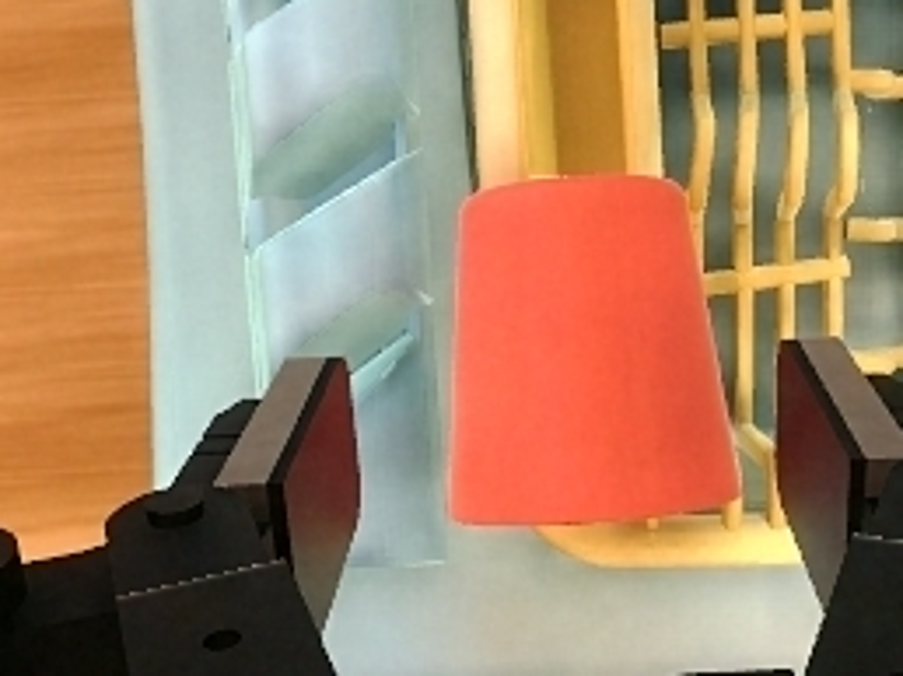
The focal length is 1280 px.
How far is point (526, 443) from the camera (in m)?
0.17
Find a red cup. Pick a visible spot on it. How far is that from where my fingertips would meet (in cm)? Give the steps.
Where the fingertips would meet: pixel (566, 431), depth ≈ 15.6 cm
Red cup: pixel (579, 309), depth ≈ 17.2 cm
Forward = object depth - fingertip depth = 17.2 - 15.6 = 1.6 cm
Right of the fingertips ≈ 0.1 cm
Down from the fingertips ≈ -1.5 cm
Total distance = √(forward² + right² + down²) = √(1.6² + 0.1² + (-1.5)²) = 2.2 cm
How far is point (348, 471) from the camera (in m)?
0.15
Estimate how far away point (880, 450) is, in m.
0.12
